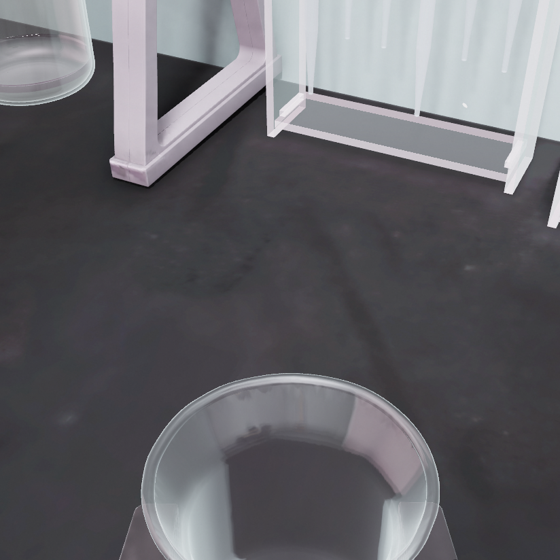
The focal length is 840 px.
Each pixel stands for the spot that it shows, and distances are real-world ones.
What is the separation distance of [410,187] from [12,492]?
0.901 ft

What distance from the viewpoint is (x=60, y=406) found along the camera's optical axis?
34.6cm

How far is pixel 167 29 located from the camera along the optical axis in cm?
62.0

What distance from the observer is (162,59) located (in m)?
0.621

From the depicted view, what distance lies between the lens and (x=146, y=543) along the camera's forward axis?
0.137 meters

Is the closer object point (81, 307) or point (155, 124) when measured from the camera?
point (81, 307)

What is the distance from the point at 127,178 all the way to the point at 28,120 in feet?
0.357

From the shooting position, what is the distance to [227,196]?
47.4 centimetres

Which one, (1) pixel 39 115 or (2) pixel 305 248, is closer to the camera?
(2) pixel 305 248

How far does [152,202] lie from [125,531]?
0.217m

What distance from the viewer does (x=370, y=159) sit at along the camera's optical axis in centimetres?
50.4

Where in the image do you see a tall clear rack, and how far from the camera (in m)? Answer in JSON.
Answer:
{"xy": [283, 3], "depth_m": 0.490}

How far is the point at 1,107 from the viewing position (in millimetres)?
562

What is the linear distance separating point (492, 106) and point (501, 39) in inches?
1.70

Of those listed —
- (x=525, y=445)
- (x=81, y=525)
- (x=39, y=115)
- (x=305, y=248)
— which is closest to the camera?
(x=81, y=525)

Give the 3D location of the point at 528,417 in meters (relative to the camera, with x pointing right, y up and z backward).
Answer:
(0.101, -0.056, -0.339)

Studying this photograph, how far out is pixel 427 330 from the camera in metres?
0.382

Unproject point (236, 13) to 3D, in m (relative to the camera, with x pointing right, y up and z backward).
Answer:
(-0.028, 0.173, -0.554)
